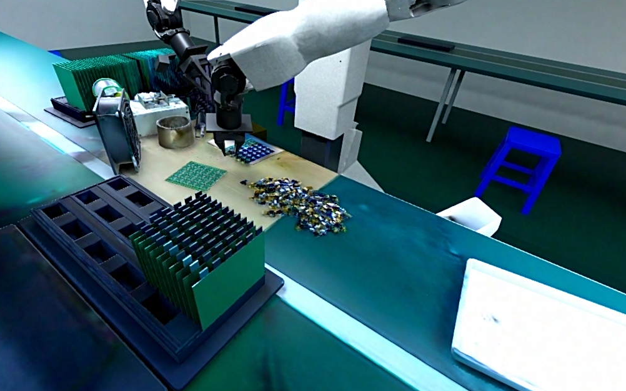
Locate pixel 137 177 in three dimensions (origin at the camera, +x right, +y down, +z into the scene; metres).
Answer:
(-0.427, -0.045, 0.722)

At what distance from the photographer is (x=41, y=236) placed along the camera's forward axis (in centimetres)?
53.7

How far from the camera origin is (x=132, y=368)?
1.237ft

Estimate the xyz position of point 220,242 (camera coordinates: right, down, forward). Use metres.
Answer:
(-0.126, 0.064, 0.404)

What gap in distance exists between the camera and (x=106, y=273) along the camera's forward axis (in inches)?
18.07

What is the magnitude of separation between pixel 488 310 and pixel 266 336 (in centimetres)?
37.5

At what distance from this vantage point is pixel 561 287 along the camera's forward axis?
572mm

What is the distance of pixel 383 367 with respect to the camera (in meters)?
0.421

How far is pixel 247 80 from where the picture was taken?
628 mm

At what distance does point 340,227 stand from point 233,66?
38.9 cm

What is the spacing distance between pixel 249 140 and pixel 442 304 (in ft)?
2.259

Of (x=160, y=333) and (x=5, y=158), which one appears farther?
(x=5, y=158)

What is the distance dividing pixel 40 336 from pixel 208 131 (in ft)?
1.462

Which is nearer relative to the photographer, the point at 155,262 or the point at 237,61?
the point at 155,262

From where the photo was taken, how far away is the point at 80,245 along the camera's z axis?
1.638 ft

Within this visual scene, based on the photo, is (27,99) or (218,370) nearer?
(218,370)

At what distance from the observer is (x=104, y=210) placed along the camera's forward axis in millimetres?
585
